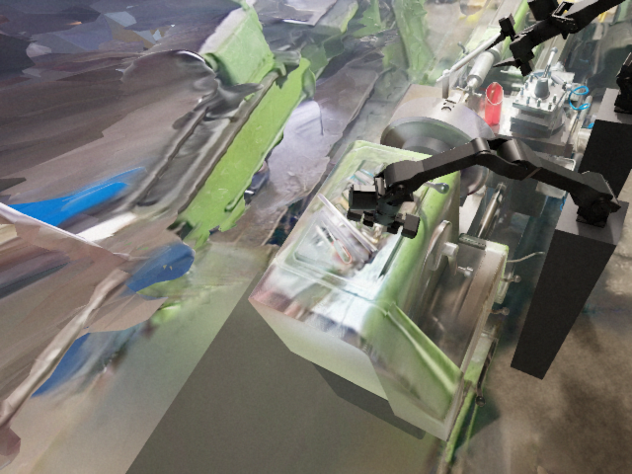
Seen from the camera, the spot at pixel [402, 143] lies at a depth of 1.6 m.
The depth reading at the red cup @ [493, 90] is 1.7 m.
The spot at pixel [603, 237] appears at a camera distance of 1.1 m.
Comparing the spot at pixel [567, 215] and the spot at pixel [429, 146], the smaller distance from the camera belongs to the spot at pixel [567, 215].
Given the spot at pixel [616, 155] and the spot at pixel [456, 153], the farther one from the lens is the spot at pixel [616, 155].
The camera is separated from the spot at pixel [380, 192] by 1.0 m.
